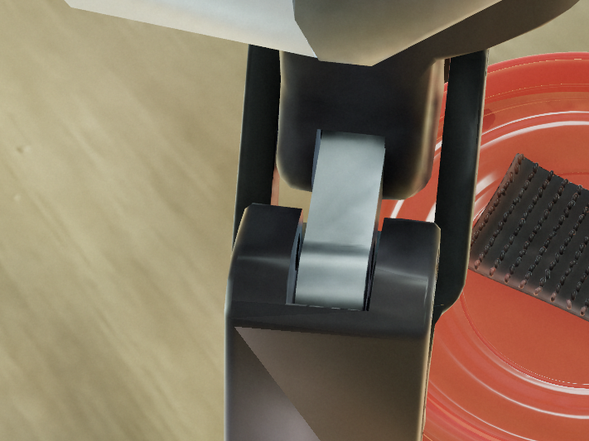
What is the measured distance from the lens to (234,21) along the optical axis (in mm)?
241

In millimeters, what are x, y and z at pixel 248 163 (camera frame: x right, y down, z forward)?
(-7, -8, 442)

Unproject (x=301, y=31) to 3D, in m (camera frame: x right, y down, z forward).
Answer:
(0.001, -0.015, 0.236)

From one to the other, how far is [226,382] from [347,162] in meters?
0.034

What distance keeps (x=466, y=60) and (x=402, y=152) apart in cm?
2.5

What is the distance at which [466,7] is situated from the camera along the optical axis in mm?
243

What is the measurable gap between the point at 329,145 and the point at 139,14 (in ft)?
0.535

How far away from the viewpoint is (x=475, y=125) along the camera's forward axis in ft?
1.433

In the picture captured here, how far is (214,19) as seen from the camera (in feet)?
0.797

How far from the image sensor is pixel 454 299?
445 mm

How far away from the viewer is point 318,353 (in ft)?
1.324

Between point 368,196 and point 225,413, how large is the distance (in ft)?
0.120

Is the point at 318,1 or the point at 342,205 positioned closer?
the point at 318,1

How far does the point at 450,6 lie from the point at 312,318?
0.163 meters

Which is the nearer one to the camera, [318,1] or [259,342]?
[318,1]

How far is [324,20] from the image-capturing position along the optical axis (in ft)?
0.768

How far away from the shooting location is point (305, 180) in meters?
0.421

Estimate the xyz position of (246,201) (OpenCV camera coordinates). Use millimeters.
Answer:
(-7, -3, 444)

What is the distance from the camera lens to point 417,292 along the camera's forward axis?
39.8cm
